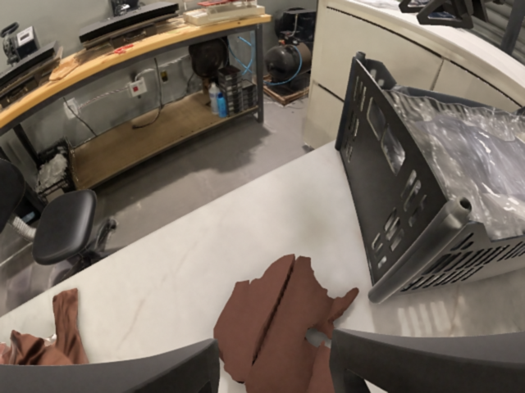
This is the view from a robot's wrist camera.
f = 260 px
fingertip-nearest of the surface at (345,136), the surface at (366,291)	the surface at (366,291)
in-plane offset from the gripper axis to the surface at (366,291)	4.7 inches right, then 2.4 inches down
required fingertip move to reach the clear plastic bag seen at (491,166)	12.3 inches right, then 3.7 inches up, then 7.3 inches forward
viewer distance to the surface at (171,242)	12.8 inches
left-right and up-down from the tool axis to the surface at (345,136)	5.1 inches right, then 6.0 inches up
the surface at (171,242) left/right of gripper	left
